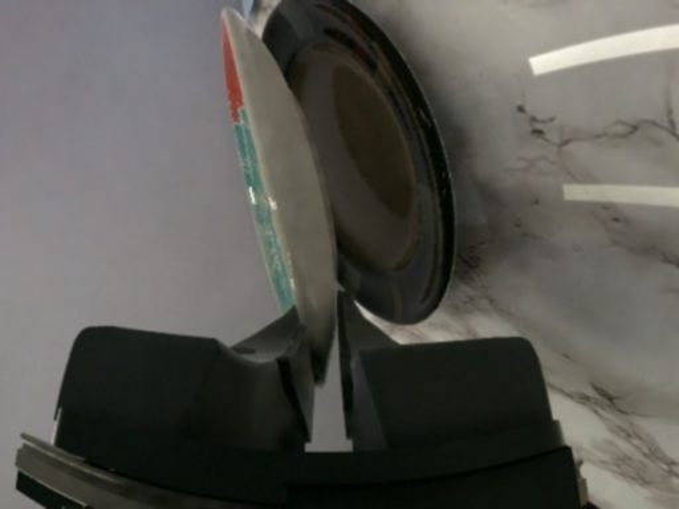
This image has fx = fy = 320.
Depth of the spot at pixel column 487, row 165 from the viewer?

4.6 in.

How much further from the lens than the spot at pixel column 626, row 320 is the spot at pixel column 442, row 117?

1.8 in.

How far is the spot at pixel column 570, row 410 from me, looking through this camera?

4.7 in.

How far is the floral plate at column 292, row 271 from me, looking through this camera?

3.3 in.

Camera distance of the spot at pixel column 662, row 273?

2.5 in.

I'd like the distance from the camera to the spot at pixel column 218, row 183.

13.0 in.

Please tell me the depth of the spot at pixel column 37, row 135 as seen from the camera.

9.2 in.

